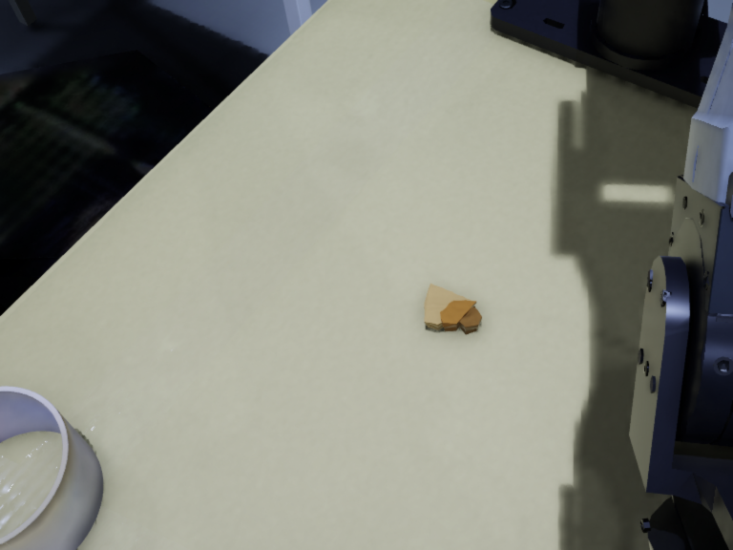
Relative to the camera, the pale hollow cylinder at <78, 479> sits at a depth of 40.9 centimetres.
In the real scene, point <198, 337> and the brown angular chunks at <439, 310> are separated by 13.6 centimetres, point to point.
The brown angular chunks at <439, 310> sits 47.1 centimetres from the camera.
Of point <694, 302> and point <349, 266>, the more remote from the camera is point <349, 266>.
The distance from the camera to point <198, 337> is 48.5 centimetres.
Point <336, 462> and point <694, 302> sit about 26.5 centimetres from each other.
In the depth comparison of point <581, 207> and point <336, 462>, the closer one is point <336, 462>.
